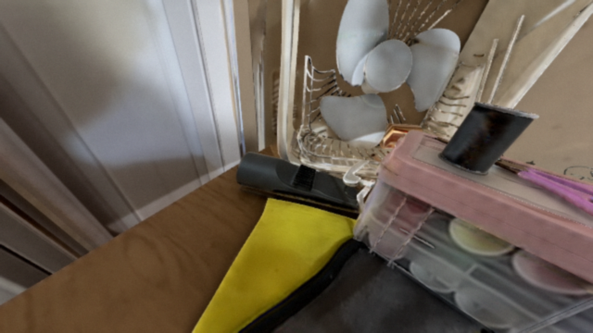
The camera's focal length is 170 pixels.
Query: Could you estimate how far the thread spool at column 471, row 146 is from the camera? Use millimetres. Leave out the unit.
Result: 92
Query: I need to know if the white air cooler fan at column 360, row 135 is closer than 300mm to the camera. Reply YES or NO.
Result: YES
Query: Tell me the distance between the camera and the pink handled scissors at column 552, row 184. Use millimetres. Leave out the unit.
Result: 90
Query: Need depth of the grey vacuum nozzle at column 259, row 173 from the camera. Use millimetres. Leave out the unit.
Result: 162
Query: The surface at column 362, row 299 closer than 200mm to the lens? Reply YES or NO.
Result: YES
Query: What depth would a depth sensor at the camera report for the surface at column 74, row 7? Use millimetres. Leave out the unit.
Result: 169
